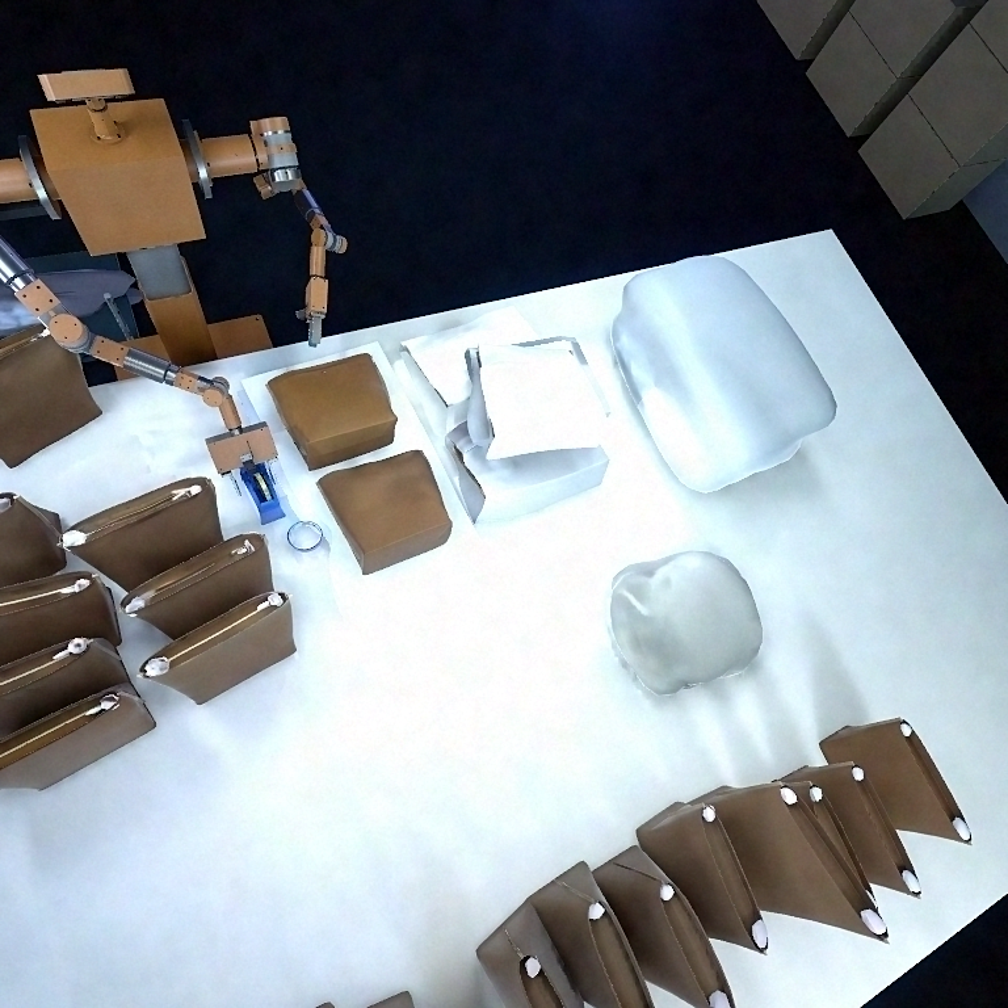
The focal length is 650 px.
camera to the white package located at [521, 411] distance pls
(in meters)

1.74

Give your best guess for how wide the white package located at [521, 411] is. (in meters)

0.31

